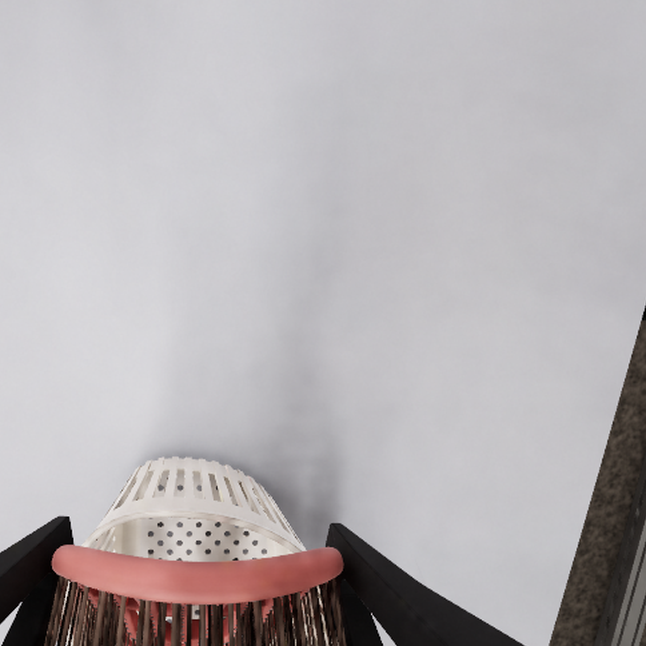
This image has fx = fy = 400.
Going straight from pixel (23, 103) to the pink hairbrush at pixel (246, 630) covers 27.2 cm.
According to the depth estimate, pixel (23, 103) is 20.8 cm from the camera.
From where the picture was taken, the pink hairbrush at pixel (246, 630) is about 9.3 cm away.
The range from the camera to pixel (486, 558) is 27.7 cm.
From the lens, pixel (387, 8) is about 28.1 cm away.
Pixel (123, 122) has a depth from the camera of 22.6 cm.
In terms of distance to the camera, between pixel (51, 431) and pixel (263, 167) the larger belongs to pixel (263, 167).
